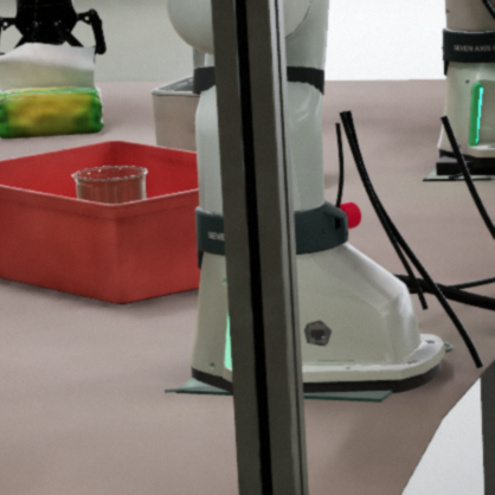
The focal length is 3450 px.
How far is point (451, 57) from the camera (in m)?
3.981
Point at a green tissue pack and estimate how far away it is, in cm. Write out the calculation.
Location: (34, 113)
Edges: (47, 87), (50, 135)
Apparent size = √((50 - 47)² + (135 - 87)²) = 48 px
Real size ≈ 6.5 cm
Distance from the camera = focal length · real size / apparent size = 3450 · 6.5 / 48 = 467.2 cm
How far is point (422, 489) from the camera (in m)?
5.397
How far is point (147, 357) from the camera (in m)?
3.151
